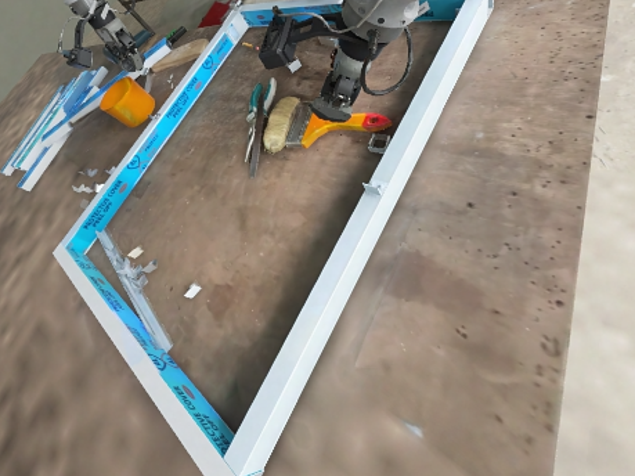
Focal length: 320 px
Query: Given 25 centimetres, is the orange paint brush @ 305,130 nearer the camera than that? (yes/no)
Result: no
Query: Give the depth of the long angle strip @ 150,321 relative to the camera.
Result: 55.5 centimetres
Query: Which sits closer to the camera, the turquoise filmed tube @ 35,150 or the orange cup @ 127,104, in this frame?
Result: the orange cup
